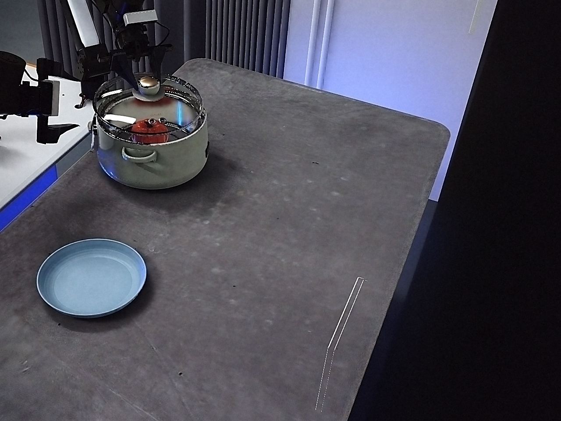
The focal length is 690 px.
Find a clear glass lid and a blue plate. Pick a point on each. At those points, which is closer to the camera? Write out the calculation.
Clear glass lid: at (171, 114), depth ≈ 144.3 cm
Blue plate: at (77, 288), depth ≈ 127.0 cm
Compare the depths: 127.0 < 144.3
Closer: blue plate
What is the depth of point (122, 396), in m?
1.107
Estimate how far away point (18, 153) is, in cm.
156.8
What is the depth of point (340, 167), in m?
1.640
